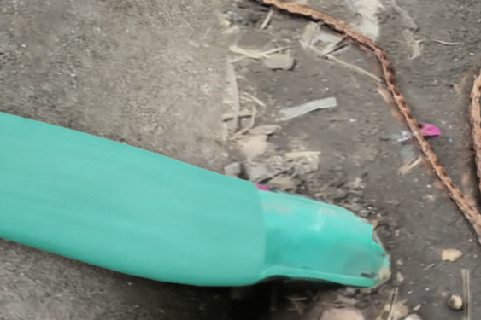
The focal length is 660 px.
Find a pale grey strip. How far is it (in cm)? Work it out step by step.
Position in the image: (288, 116)
Endpoints: (279, 117), (335, 99)
Apparent span = √((335 − 279)² + (117 − 99)²) = 59 px
Physical span ≈ 5.8 cm
Depth = focal length × physical span ÷ apparent span = 660 × 5.8 ÷ 59 = 64.9 cm
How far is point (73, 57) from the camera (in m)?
0.679
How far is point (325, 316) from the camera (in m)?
0.606
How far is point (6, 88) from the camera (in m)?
0.670
